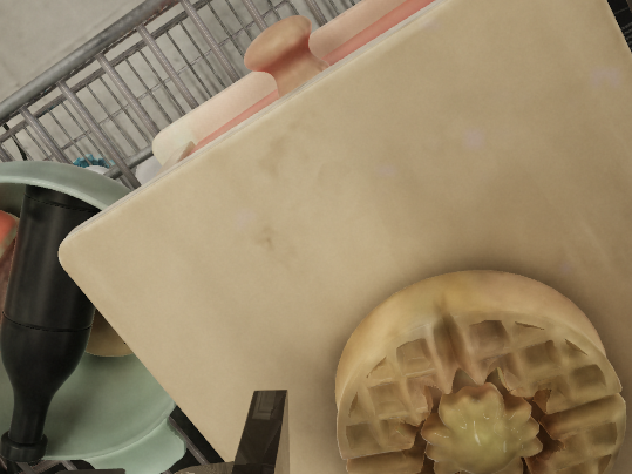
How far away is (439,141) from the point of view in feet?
0.58

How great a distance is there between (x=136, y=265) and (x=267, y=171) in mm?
45

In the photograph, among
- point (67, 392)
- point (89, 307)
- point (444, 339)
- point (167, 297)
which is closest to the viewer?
point (444, 339)

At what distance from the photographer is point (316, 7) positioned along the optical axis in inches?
10.74

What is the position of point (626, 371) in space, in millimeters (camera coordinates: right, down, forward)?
(85, 37, 201)

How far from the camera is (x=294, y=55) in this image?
21.8 centimetres

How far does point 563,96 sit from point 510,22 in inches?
0.85

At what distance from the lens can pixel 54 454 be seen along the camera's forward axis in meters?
0.29

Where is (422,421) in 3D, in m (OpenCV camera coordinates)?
(0.027, 0.047, 0.189)

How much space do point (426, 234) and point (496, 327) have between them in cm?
3.0

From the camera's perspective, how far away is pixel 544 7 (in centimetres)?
16.4

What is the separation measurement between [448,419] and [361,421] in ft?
0.07

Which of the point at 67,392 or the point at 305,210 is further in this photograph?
the point at 67,392

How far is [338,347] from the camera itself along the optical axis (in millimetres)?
203

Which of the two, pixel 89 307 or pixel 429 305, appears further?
pixel 89 307

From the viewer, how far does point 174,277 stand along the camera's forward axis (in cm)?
19.7

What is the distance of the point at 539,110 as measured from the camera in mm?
174
